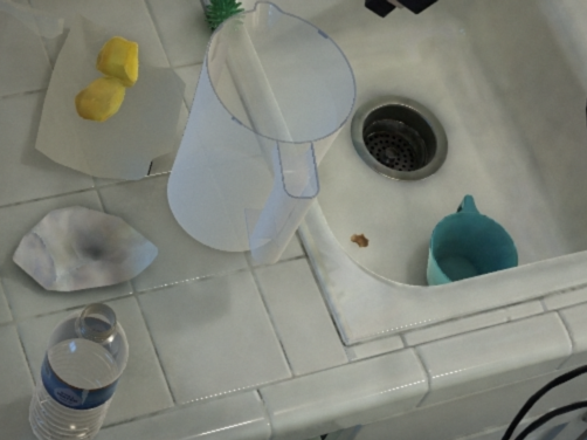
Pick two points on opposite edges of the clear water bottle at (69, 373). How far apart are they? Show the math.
Actual size ≈ 6.0 cm
Edge pixels: (42, 365), (116, 387)
Size in pixels = √((116 - 42)² + (387 - 365)²) = 77 px
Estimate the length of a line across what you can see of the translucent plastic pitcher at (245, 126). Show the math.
Actual size ≈ 12.0 cm
Edge pixels: (191, 104), (322, 158)
Size in pixels = √((322 - 191)² + (158 - 104)²) = 142 px
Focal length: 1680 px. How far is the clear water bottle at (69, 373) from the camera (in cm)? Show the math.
Distance = focal length × actual size / size in pixels = 1680 × 6.0 / 77 = 130.9 cm
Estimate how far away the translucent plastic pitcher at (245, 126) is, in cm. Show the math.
Distance = focal length × actual size / size in pixels = 1680 × 12.0 / 142 = 142.0 cm
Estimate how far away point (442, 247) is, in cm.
182.1
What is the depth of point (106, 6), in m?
1.63
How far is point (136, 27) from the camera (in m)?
1.62
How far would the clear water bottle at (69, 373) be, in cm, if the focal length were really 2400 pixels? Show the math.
Distance = focal length × actual size / size in pixels = 2400 × 6.0 / 77 = 187.0 cm
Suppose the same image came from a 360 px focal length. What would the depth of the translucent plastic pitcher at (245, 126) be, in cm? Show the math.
Distance = focal length × actual size / size in pixels = 360 × 12.0 / 142 = 30.4 cm
